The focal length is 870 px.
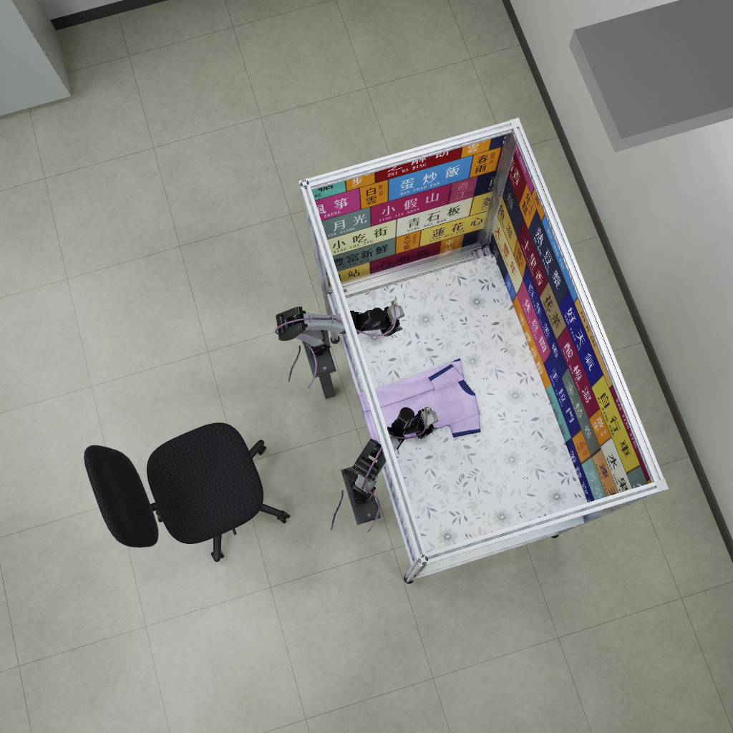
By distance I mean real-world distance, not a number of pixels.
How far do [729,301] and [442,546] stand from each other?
1461mm

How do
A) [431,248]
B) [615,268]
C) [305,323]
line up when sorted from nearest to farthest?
[305,323] → [431,248] → [615,268]

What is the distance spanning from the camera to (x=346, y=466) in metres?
4.21

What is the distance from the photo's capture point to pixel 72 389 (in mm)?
4341

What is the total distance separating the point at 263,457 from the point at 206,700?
1127 millimetres

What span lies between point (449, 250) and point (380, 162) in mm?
1011

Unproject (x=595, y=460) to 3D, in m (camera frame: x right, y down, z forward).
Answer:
(0.826, 0.339, 3.134)

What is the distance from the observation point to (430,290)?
3.65 m

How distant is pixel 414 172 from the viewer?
9.693ft

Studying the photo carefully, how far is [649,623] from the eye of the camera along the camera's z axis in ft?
13.07

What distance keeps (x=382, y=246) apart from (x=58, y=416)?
76.06 inches

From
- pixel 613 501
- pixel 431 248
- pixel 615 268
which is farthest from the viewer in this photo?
pixel 615 268

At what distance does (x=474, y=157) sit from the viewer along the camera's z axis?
298.4 centimetres

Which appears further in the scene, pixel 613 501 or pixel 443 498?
pixel 443 498

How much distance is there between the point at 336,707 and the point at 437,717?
0.45 meters

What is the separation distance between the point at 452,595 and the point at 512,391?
1.11m

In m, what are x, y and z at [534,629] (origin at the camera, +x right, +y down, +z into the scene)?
(0.768, 1.204, 3.987)

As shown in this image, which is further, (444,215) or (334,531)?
(334,531)

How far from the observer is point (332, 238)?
326.4cm

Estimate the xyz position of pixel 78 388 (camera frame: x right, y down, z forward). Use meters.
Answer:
(-1.436, 0.109, 4.342)

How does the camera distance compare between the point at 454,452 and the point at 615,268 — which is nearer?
the point at 454,452

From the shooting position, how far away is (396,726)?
389.0 cm

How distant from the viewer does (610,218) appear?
430.5cm
